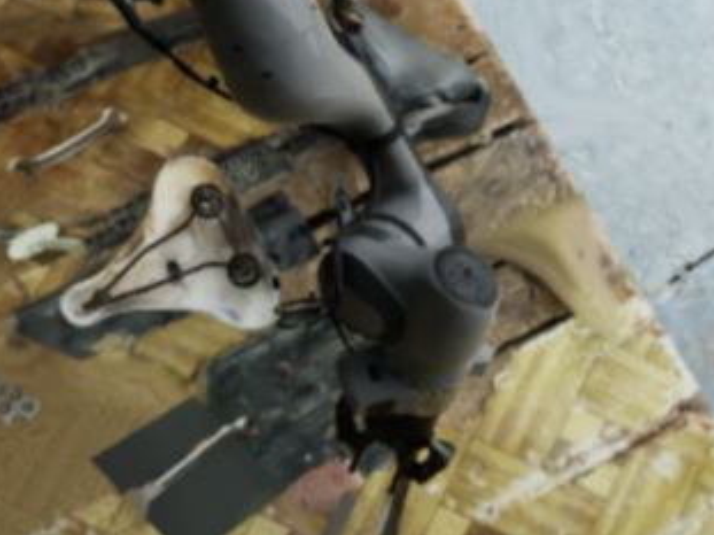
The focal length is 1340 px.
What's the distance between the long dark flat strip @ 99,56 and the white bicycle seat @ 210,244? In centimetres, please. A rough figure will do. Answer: The distance is about 28 cm.
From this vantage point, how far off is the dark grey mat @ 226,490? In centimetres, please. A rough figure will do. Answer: It's roughly 156 cm from the lens.
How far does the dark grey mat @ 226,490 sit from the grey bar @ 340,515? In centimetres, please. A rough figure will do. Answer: Approximately 14 cm.
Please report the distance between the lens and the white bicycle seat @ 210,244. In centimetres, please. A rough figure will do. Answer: Roughly 164 cm.
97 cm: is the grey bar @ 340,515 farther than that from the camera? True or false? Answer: True.
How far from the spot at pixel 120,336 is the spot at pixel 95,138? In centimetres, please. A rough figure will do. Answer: About 25 cm, straight-line.
